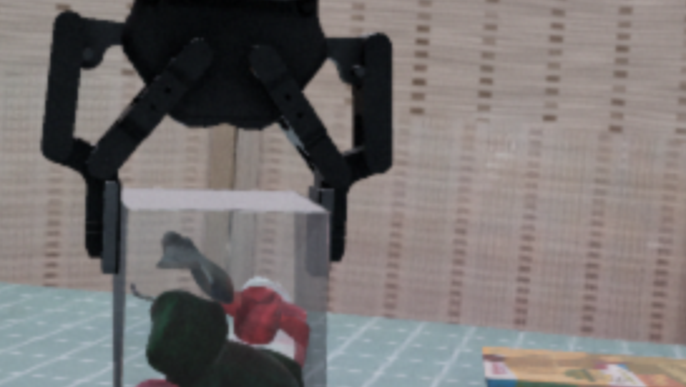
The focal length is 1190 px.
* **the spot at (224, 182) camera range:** 122.9 cm
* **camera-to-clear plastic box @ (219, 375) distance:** 47.4 cm
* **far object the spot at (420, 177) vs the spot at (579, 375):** The spot at (420, 177)
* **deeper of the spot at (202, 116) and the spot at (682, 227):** The spot at (682, 227)
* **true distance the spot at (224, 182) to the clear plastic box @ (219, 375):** 76.3 cm
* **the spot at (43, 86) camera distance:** 120.5 cm
